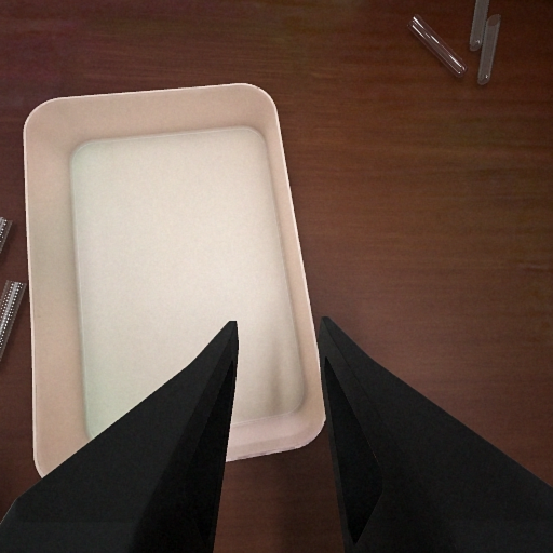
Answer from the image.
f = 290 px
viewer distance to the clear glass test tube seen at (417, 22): 10.8 in
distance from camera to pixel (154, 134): 9.7 in
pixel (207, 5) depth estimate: 10.9 in
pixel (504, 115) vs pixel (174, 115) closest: Pixel (174, 115)
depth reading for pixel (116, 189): 9.4 in
